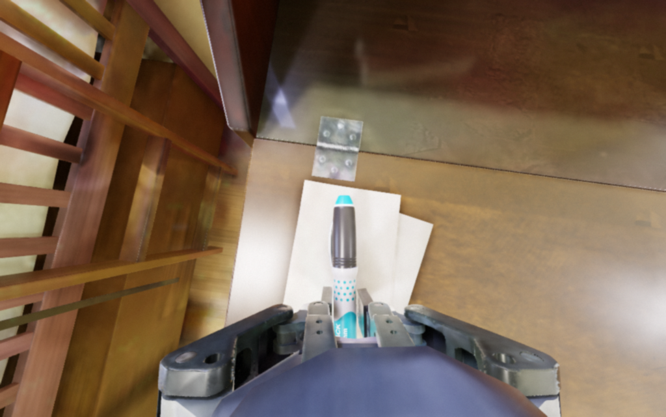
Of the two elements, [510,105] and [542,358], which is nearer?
[542,358]

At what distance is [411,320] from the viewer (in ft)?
0.367

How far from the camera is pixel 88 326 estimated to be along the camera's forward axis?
650 mm

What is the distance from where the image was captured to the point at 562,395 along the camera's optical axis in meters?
0.195

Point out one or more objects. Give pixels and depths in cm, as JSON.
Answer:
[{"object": "marker", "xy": [340, 304], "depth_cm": 14.6}]

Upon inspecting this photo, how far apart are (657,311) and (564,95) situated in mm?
222

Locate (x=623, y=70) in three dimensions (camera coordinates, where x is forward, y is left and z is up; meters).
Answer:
(0.212, -0.292, 0.138)

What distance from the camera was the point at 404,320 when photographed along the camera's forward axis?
0.370 feet

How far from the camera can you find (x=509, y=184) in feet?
0.668

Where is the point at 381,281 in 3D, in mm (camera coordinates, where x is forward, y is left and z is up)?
(193, -44, -66)

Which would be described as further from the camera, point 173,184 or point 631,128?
point 173,184

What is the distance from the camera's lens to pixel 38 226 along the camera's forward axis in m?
0.459

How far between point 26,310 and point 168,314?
1.212 feet

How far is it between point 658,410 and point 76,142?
1.326m

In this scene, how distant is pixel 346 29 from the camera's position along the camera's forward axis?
21.7cm

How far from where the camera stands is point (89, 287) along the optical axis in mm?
661

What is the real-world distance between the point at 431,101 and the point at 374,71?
2.54 inches

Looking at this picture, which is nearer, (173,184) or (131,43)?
(131,43)
